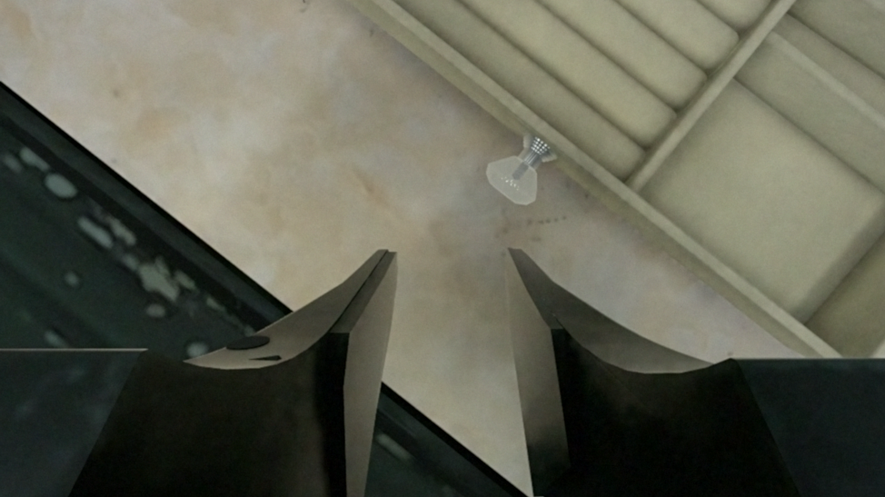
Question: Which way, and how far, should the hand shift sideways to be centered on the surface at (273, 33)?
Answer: Left: 3.1 inches

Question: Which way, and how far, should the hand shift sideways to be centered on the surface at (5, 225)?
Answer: Left: 7.9 inches

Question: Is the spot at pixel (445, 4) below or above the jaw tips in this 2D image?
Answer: Above

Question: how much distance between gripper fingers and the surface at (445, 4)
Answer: Approx. 2.9 inches

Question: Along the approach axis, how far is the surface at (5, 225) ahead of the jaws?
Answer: Approx. 1.4 inches

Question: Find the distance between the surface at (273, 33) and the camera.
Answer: Approx. 7.4 inches

